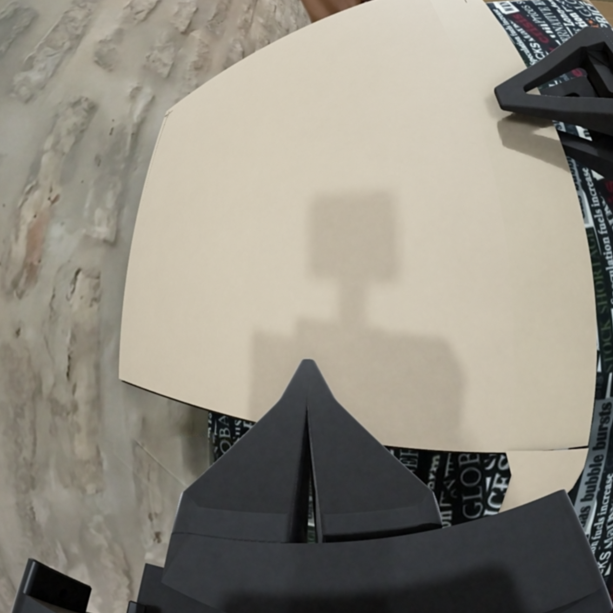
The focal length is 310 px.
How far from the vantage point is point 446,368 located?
0.127 m

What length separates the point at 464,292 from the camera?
0.413ft

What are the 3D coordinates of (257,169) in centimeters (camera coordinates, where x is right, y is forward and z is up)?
(-3.5, 20.5, 9.7)

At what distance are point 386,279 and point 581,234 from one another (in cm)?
9.8

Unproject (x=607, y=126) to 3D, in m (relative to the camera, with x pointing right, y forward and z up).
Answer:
(0.135, 0.074, 0.078)

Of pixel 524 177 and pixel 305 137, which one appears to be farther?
pixel 305 137

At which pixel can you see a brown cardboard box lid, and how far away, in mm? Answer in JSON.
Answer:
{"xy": [380, 274], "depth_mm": 148}

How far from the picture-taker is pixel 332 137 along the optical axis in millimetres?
174

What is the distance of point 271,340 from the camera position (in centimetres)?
17.9

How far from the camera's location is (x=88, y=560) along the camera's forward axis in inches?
9.15

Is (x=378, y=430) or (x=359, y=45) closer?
(x=378, y=430)

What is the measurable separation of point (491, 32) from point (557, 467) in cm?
24.9

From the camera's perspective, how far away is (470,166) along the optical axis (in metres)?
0.128

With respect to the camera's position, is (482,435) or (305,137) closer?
(482,435)

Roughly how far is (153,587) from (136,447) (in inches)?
14.02

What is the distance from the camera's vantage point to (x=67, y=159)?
271 mm

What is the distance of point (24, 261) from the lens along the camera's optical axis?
0.771ft

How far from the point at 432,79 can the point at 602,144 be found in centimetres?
10.7
